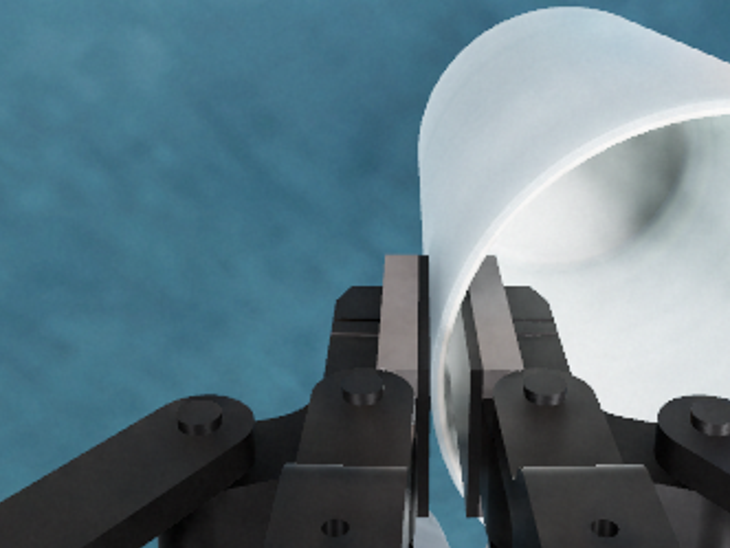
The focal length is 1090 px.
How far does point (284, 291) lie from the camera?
12.86 inches

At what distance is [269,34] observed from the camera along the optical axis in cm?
29.3

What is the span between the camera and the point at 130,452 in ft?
0.388

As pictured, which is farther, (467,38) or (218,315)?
(218,315)

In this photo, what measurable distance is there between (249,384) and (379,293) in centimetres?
18.4

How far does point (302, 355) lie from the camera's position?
33.6cm

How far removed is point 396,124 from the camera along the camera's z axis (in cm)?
30.6

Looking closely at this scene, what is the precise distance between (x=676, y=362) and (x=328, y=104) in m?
0.130

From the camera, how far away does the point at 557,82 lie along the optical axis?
0.168 meters

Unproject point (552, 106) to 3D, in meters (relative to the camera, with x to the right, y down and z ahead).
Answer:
(0.028, -0.025, 0.158)

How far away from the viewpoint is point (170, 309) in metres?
0.326

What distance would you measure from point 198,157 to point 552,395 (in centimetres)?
20.0

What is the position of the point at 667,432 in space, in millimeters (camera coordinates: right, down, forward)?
(33, 17, 120)

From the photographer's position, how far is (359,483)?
10.4 cm

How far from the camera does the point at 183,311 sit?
32.7 centimetres

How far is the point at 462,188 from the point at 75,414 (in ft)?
0.690

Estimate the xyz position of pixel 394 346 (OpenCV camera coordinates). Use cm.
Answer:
(0.4, 0.9, 14.0)

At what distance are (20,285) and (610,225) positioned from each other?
0.171 m

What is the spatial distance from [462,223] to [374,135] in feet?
0.513
